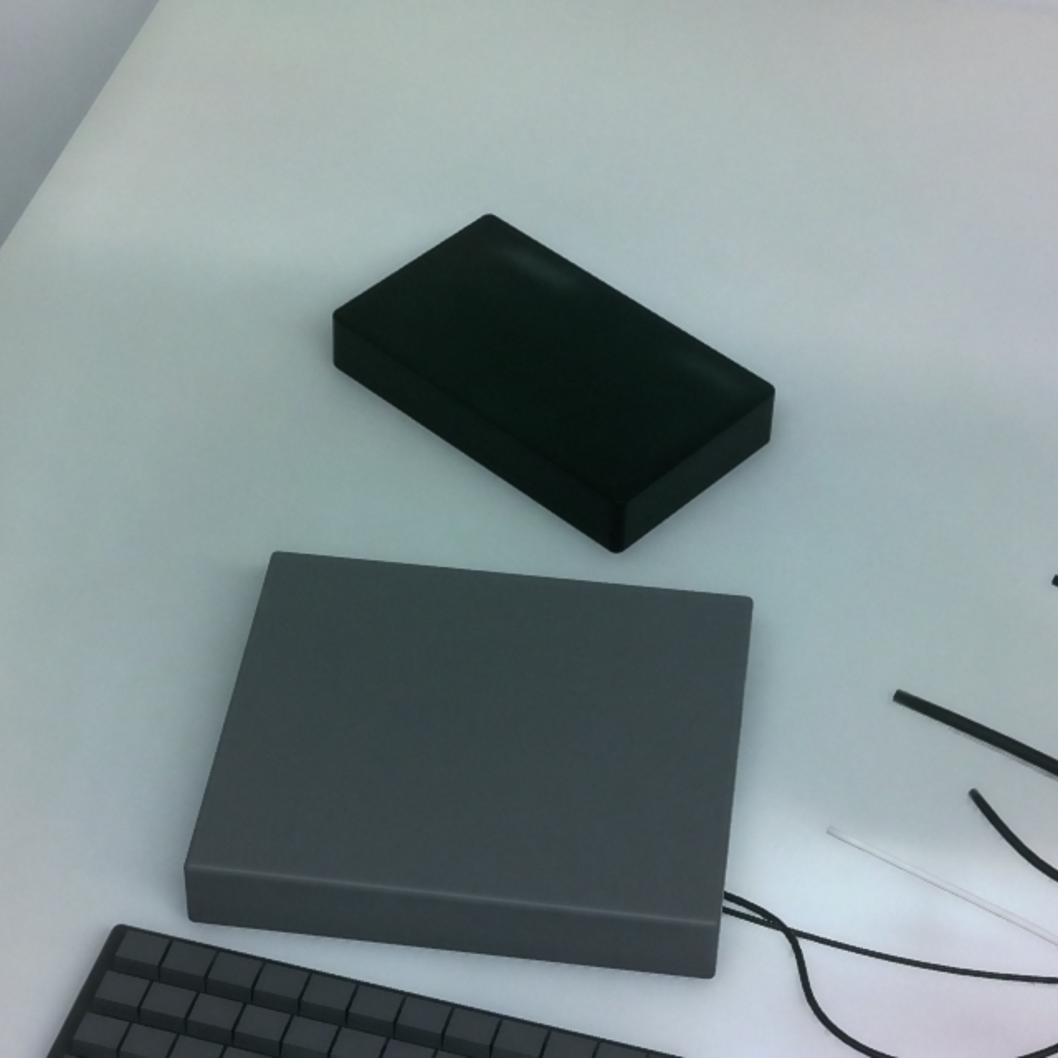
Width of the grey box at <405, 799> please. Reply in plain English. For the grey box at <405, 799>, the width is 0.21 meters.
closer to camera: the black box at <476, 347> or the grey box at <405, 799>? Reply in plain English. Between the black box at <476, 347> and the grey box at <405, 799>, the one that comes first in depth is the grey box.
